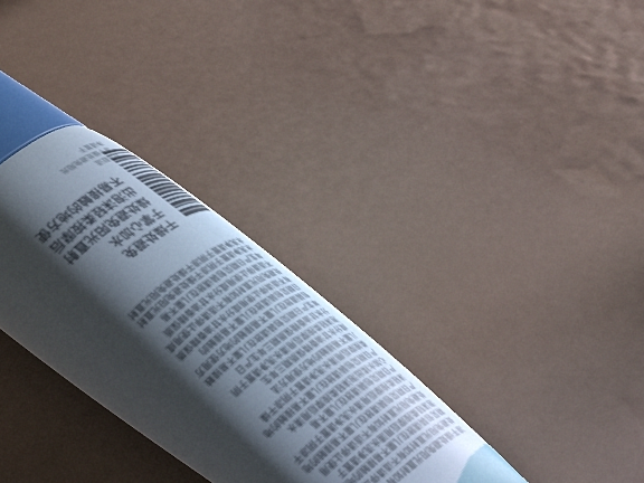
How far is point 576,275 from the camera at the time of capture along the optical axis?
556mm

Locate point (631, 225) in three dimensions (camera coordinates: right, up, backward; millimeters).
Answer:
(61, 3, -568)

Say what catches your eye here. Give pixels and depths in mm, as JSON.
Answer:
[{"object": "white tube", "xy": [124, 243], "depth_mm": 509}]

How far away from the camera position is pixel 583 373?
0.535 metres

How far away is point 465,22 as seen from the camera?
24.10 inches

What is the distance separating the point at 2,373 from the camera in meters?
0.522

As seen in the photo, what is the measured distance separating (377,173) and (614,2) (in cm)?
8.1

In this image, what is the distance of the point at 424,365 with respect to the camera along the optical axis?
1.750 feet

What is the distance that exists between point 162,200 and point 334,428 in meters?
0.056

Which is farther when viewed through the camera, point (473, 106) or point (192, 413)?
point (473, 106)

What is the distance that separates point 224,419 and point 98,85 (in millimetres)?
116

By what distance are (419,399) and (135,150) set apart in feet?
0.320

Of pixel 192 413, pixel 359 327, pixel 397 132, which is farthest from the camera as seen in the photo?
pixel 397 132

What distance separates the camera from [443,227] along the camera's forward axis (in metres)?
0.563

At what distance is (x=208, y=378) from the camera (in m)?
0.496

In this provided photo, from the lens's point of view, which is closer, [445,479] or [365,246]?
[445,479]

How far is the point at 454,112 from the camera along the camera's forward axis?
0.589 meters

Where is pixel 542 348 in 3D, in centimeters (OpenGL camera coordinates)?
(4.1, -2.0, -54.0)
